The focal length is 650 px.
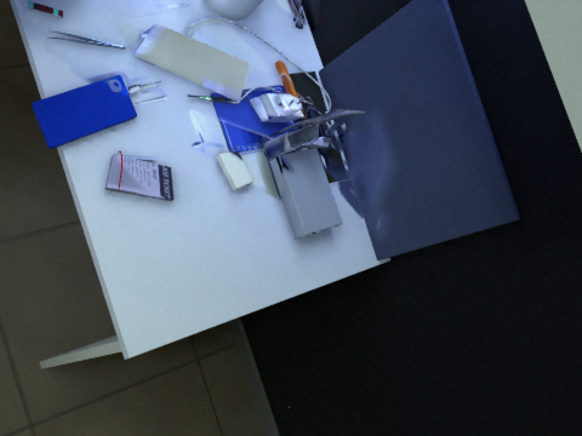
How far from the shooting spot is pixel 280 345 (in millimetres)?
1640

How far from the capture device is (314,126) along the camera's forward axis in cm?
112.1

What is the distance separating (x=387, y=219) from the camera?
3.814 ft

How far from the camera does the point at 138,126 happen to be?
1029 millimetres

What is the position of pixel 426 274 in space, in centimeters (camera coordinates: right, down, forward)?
(24.0, 10.0, 115.7)

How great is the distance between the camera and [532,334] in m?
0.999

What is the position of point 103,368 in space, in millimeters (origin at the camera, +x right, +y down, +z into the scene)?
(-468, 377, 1636)

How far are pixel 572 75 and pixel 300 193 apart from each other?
60.0 centimetres

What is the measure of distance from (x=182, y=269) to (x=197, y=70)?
1.081 feet

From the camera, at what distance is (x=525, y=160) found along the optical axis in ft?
3.074

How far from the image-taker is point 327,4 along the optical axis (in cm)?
119.9

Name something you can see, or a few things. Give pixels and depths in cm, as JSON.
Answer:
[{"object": "grey power supply", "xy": [303, 178], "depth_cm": 112.0}, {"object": "blue rectangular slab", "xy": [96, 105], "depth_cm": 99.0}, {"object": "small white box", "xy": [234, 176], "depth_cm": 107.3}, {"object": "orange utility knife", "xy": [286, 82], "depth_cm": 118.1}, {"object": "white charger", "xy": [280, 109], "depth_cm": 111.3}, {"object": "job ticket packet", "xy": [150, 178], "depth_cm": 100.7}]

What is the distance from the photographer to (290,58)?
3.986 ft

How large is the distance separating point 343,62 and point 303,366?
0.754 metres

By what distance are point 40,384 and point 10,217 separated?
1.351ft

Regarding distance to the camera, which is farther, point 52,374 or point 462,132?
point 52,374

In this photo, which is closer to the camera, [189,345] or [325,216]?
[325,216]

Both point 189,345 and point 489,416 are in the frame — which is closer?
point 489,416
